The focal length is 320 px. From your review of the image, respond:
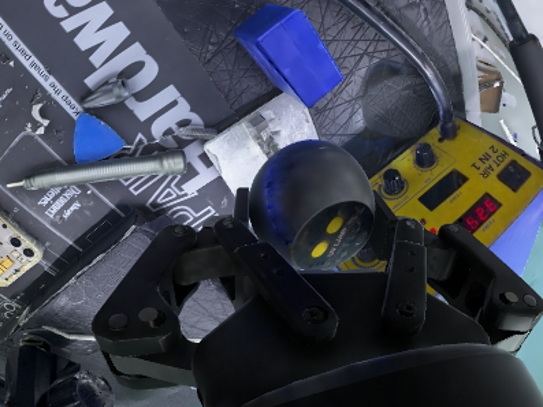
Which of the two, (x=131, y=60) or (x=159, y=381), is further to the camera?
(x=131, y=60)

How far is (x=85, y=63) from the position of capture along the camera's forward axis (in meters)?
0.156

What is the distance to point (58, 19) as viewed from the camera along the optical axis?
133mm

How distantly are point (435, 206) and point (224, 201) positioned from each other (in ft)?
0.561

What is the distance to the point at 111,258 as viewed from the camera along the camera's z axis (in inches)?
8.42

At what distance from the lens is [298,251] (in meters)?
0.137

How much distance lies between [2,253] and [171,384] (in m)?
0.221

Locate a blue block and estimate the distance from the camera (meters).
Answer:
(278, 52), 0.150 meters

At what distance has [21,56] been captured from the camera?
0.442ft

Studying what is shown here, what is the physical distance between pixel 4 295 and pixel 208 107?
26.8 cm

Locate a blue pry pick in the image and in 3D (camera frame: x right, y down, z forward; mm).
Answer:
[93,141], at (-116, -41, 183)

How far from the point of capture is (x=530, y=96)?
0.561ft

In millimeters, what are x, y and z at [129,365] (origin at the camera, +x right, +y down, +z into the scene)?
(-37, 44, 72)

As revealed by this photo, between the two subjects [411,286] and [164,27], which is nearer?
[411,286]

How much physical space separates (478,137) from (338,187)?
0.681ft

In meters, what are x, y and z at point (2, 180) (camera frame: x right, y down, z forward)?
(-0.194, -0.016, 0.170)

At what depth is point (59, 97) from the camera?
0.526 feet

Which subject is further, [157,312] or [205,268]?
[205,268]

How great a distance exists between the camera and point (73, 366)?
241 millimetres
